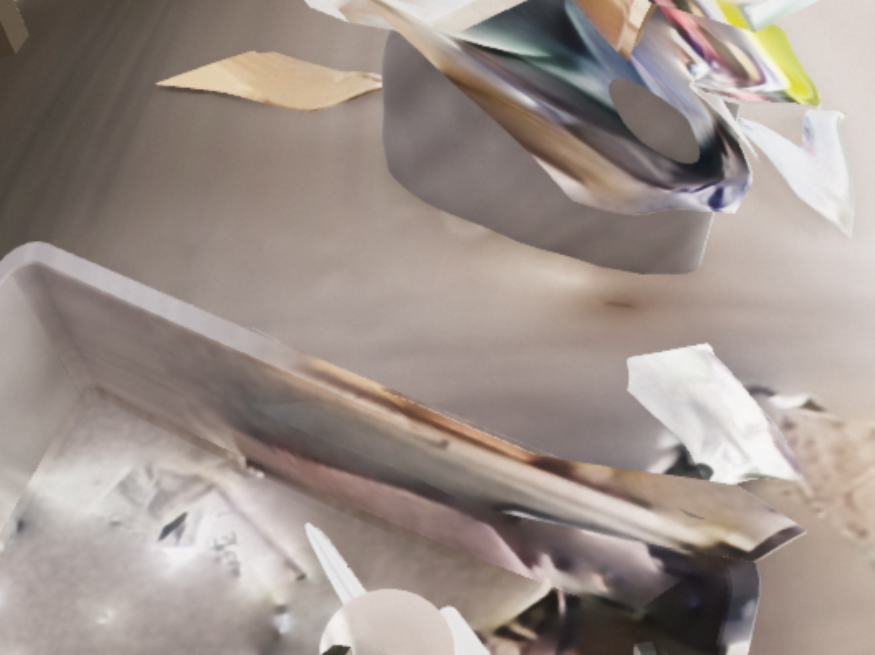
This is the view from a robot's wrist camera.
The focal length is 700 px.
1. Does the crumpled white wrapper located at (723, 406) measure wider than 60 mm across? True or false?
False.
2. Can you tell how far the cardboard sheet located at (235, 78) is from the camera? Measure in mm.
516 mm.
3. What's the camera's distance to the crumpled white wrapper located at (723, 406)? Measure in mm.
330 mm.
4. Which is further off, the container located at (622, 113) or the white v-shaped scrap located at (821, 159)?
The white v-shaped scrap.
